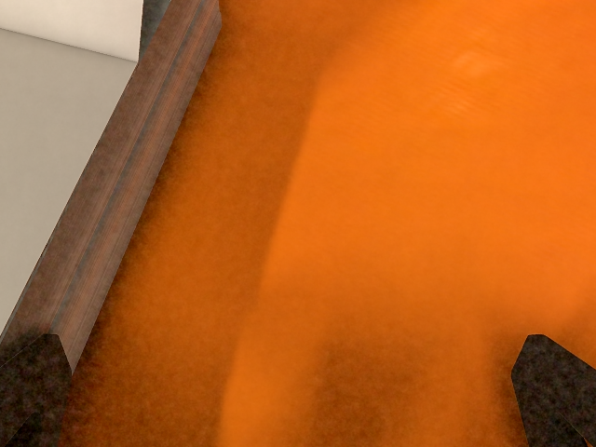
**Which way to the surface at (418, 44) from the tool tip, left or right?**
right

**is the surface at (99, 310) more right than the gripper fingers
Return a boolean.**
False

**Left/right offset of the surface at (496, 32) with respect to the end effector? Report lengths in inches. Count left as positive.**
-2.9

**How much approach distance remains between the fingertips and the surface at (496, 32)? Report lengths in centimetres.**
10.8

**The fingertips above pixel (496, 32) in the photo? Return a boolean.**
False

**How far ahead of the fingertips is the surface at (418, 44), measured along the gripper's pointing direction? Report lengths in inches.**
4.0

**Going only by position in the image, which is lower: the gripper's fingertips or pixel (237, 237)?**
The gripper's fingertips

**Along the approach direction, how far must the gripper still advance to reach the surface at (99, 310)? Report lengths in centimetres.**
2.1

